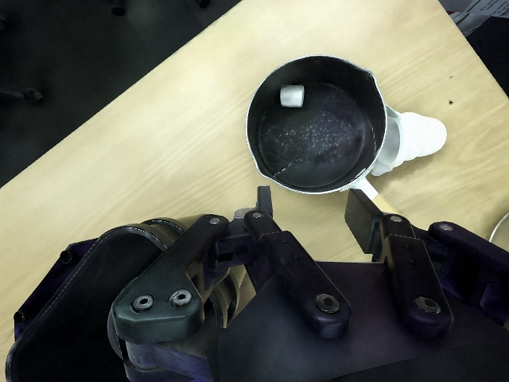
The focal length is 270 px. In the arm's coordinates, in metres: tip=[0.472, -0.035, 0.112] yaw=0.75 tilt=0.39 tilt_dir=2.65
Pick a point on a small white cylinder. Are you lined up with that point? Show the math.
Small white cylinder: at (296, 100)
Going straight down, the gripper lands at: (300, 192)
Error right in the picture ≈ -0.009 m
Error up in the picture ≈ 0.123 m
Picture right, in the arm's axes = (cos(yaw), sin(yaw)) = (cos(0.75), sin(0.75)) = (0.732, 0.682)
Picture up, in the arm's axes = (-sin(yaw), cos(yaw)) = (-0.682, 0.732)
Move = error right · picture right + error up · picture up = -0.009 · (0.732, 0.682) + 0.123 · (-0.682, 0.732) = (-0.090, 0.084) m
Goal = tip + move = (0.472, -0.035) + (-0.090, 0.084) = (0.382, 0.049) m
Distance to move = √((-0.090)² + 0.084²) = 0.123 m
Lined up (within 0.02 m)? 0.123 ≥ 0.02, so no
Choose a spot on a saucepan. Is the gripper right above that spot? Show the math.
Saucepan: at (278, 142)
Going straight down, the gripper lands at: (300, 192)
Error right in the picture ≈ -0.032 m
Error up in the picture ≈ 0.070 m
Picture right, in the arm's axes = (cos(yaw), sin(yaw)) = (cos(0.75), sin(0.75)) = (0.732, 0.682)
Picture up, in the arm's axes = (-sin(yaw), cos(yaw)) = (-0.682, 0.732)
Move = error right · picture right + error up · picture up = -0.032 · (0.732, 0.682) + 0.070 · (-0.682, 0.732) = (-0.071, 0.029) m
Goal = tip + move = (0.472, -0.035) + (-0.071, 0.029) = (0.401, -0.006) m
Distance to move = √((-0.071)² + 0.029²) = 0.077 m
Lined up (within 0.02 m)? 0.077 ≥ 0.02, so no
